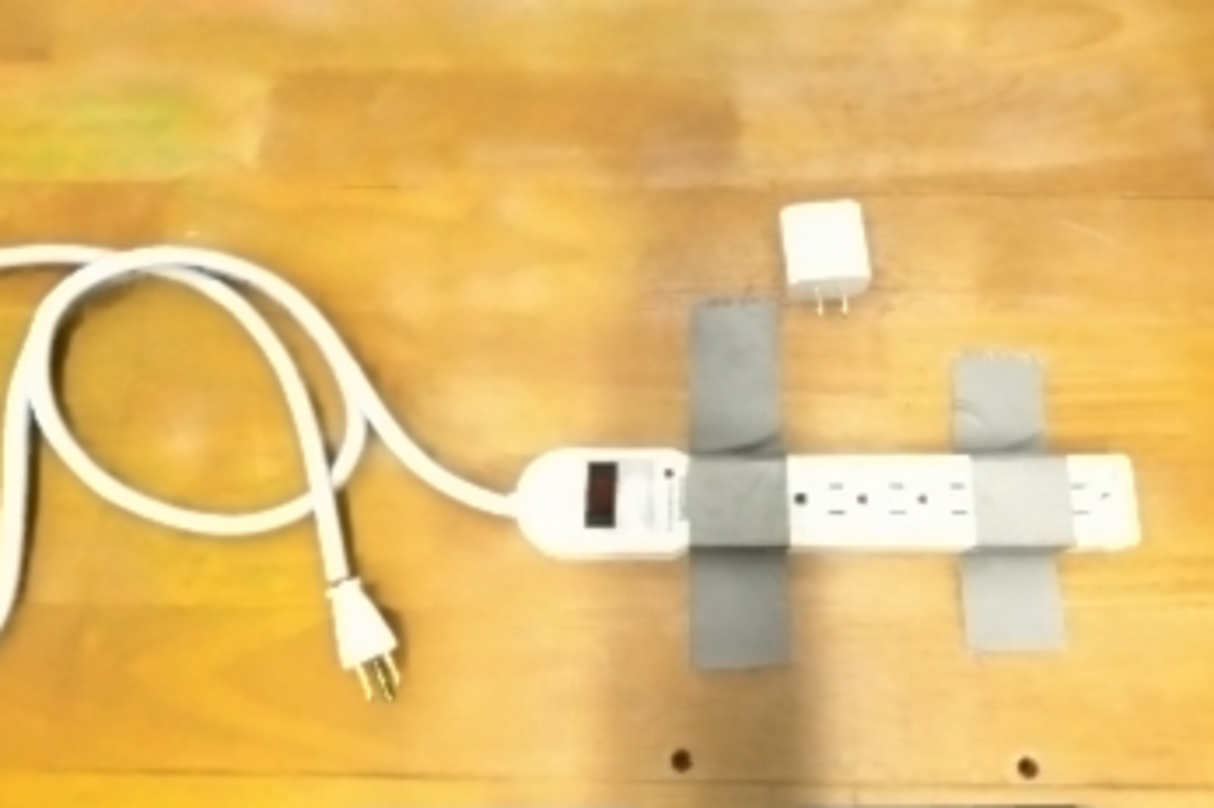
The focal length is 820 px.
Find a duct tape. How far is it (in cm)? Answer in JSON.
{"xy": [1012, 445], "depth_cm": 41.5}
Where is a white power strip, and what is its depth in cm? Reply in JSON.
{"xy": [879, 498], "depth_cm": 38.2}
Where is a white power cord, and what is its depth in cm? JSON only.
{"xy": [103, 271], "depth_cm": 41.4}
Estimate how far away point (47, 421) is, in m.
0.41
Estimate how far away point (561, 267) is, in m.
0.44
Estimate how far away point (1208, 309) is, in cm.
43.8
